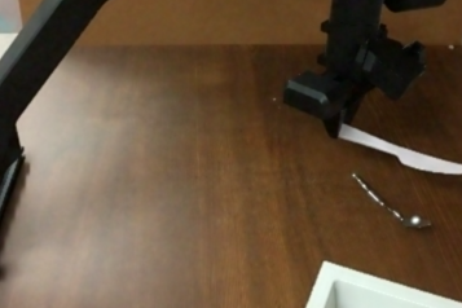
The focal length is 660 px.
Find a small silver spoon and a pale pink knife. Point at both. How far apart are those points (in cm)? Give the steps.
Small silver spoon: at (359, 177), depth ≈ 85.1 cm
Pale pink knife: at (363, 136), depth ≈ 78.7 cm
Gap in the image plane ≈ 5.8 cm
Depth gap = 85.1 - 78.7 = 6.4 cm
Straight-line distance = sqrt(gap in the image plane^2 + depth gap^2) = sqrt(5.8^2 + 6.4^2) = 8.6 cm
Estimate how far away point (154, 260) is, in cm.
70.7
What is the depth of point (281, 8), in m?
1.17
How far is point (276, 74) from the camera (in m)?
1.10
